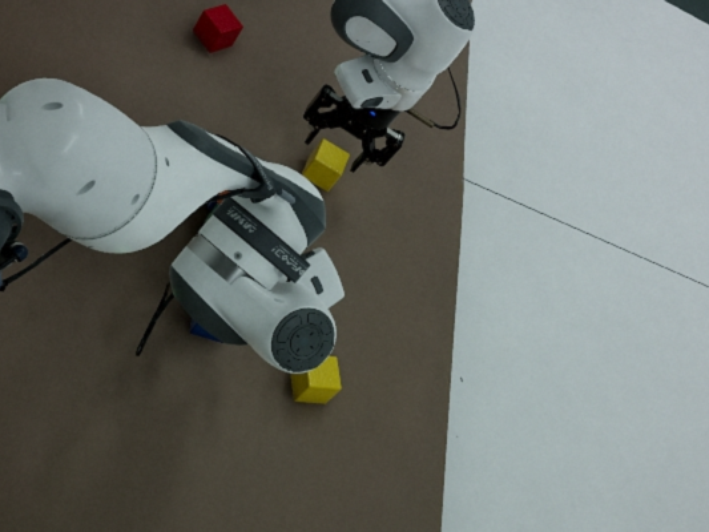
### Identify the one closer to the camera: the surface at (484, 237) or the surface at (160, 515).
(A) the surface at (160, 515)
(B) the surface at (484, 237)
A

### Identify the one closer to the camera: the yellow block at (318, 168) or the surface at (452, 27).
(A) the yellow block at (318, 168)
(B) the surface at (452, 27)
B

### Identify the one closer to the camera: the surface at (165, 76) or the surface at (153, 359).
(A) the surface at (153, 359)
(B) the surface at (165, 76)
A

